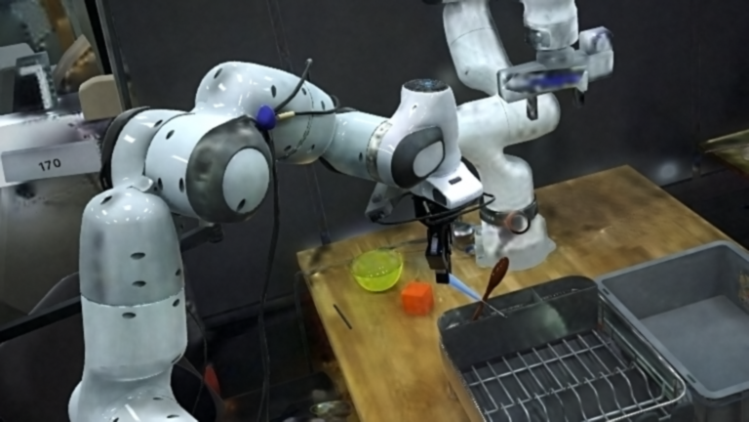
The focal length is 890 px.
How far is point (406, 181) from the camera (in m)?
1.272
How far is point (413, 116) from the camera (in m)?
1.281
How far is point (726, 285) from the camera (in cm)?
175.3
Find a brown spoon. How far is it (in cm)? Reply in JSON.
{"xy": [494, 276], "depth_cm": 162.6}
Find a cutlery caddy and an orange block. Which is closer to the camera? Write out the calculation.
Cutlery caddy: pixel (493, 344), depth ~ 161.2 cm
Orange block: pixel (414, 300), depth ~ 188.1 cm
Compare the depths: 161.2 < 188.1
Closer: cutlery caddy
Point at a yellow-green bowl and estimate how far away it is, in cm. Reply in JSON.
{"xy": [380, 265], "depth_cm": 207.0}
